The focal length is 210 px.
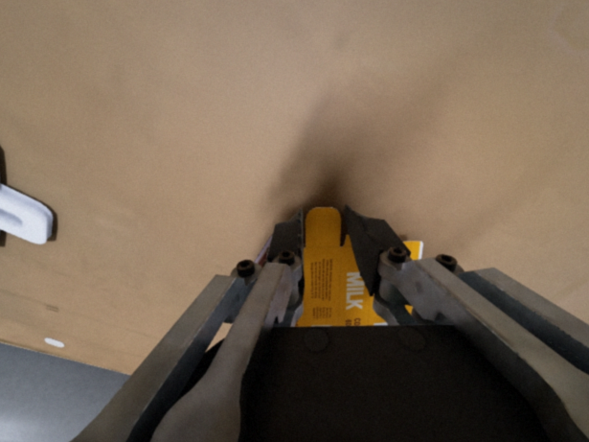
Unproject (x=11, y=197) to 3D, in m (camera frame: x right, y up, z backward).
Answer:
(-0.195, 0.016, -0.147)

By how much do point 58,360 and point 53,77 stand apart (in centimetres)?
38.5

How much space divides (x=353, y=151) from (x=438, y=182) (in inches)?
2.26

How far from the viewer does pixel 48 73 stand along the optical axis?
112mm

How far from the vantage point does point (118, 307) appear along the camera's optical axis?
209mm

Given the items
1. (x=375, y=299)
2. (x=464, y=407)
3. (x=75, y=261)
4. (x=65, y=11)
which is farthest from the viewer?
(x=75, y=261)

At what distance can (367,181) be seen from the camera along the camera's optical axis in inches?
5.09

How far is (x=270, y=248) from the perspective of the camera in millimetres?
78

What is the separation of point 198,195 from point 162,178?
0.080 feet

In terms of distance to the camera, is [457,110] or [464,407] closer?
[464,407]

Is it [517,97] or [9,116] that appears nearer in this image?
[517,97]

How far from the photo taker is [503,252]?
14.9 cm

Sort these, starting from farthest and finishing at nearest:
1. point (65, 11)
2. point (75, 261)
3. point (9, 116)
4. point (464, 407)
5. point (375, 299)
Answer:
point (75, 261) → point (9, 116) → point (65, 11) → point (375, 299) → point (464, 407)

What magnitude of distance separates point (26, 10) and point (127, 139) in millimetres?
61

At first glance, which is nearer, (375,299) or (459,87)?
(375,299)

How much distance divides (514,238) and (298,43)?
187mm

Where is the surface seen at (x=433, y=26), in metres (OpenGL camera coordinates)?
(0.062, 0.087, -0.091)

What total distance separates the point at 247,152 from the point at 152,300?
178mm

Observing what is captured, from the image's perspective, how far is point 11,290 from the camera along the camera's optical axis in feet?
0.669

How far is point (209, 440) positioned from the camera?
0.99 inches

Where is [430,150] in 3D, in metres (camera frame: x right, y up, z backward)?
(0.079, 0.041, -0.117)

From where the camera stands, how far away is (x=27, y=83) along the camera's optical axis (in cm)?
11.5

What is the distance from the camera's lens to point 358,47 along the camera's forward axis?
0.097m
